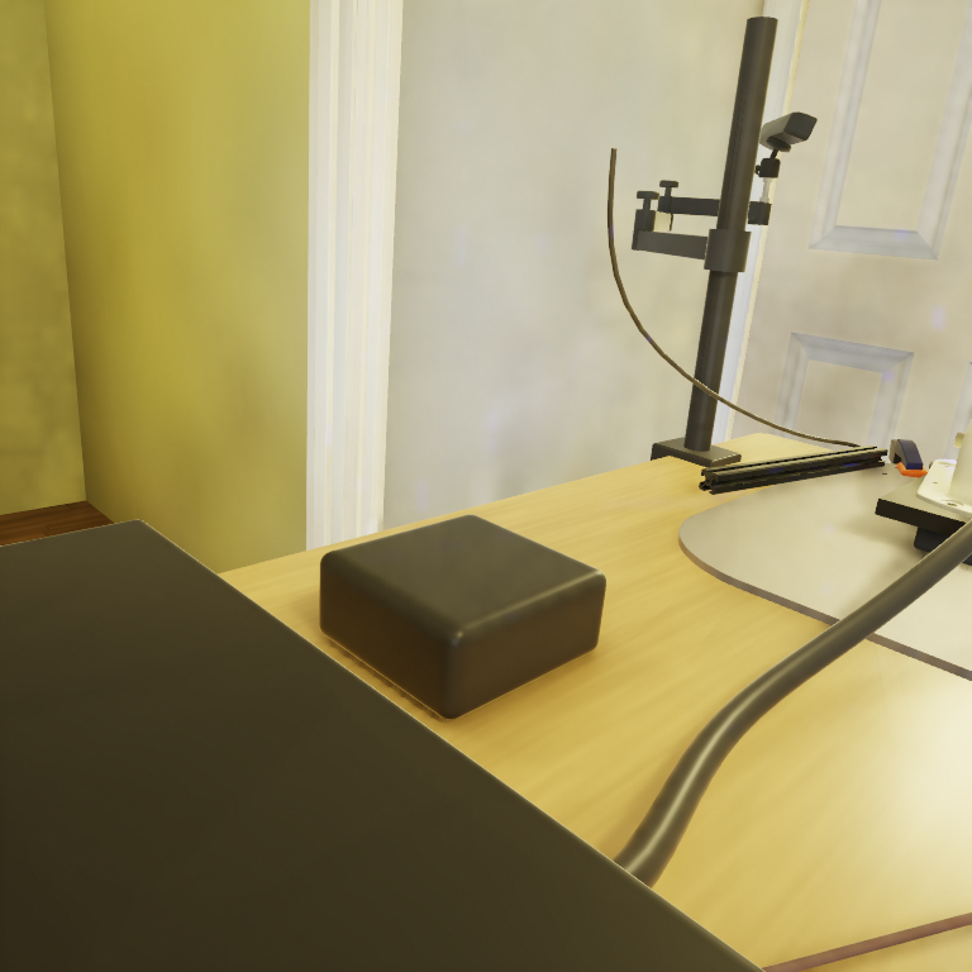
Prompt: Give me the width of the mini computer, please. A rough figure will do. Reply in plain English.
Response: In reality, the mini computer is 15 cm wide.

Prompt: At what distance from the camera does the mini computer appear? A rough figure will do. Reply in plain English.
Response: The camera depth at the mini computer is 38 cm.

